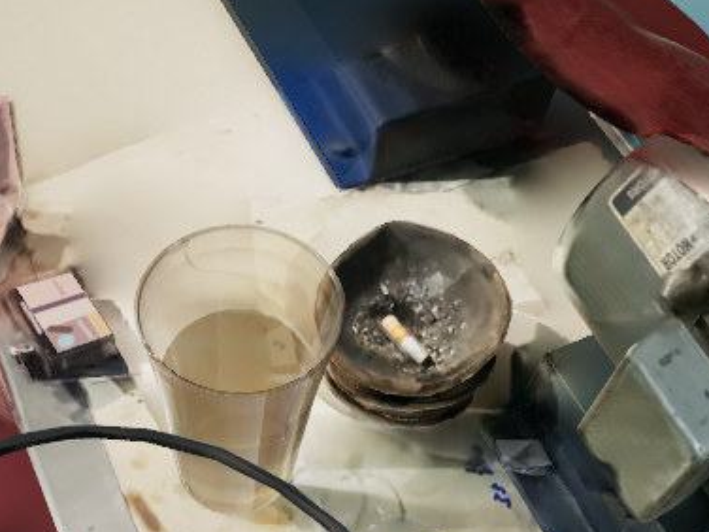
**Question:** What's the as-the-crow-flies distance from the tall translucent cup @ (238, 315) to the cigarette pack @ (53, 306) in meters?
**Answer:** 0.136 meters

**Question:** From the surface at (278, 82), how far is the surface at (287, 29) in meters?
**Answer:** 0.038 meters

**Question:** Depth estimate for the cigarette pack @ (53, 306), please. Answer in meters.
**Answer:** 0.546 meters

